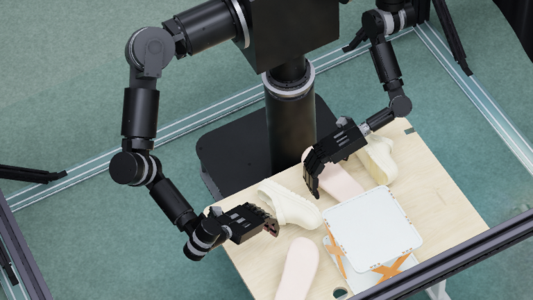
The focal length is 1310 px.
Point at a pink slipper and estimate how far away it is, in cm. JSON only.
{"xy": [306, 266], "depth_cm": 420.2}
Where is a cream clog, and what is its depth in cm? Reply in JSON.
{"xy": [278, 196], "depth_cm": 436.0}
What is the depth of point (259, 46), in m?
3.982
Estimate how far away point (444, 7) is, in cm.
547.9
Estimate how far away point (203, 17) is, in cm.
385.8
